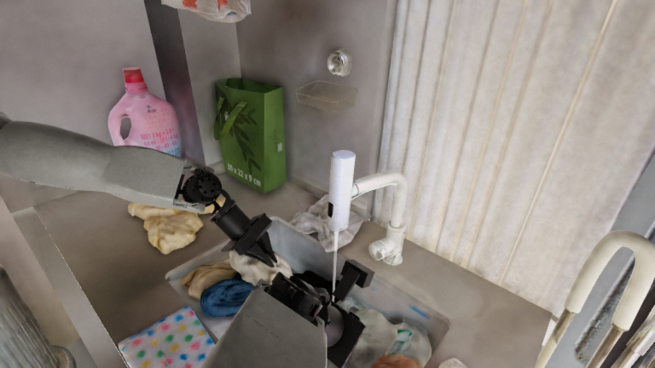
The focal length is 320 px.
Question: Which is closer to the camera if you compare the white faucet and the translucent soap dish?
Answer: white faucet

Question: If you measured straight from the green shopping bag at [255, 136] to the translucent soap dish at [331, 99] with a ruler, what would you get? Measure in mm. Leave out the unit.
Answer: 283

Question: Give the depth of the folded drying stand relative to the camera. Measure in mm. Leave out the unit.
Answer: 534

Question: 100 millimeters of clearance, enough for the green shopping bag? Return a boolean.
Answer: False

Question: Work out how far the green shopping bag is from the camera's viewpoint. Measure in mm. Leave out the unit.
Answer: 919

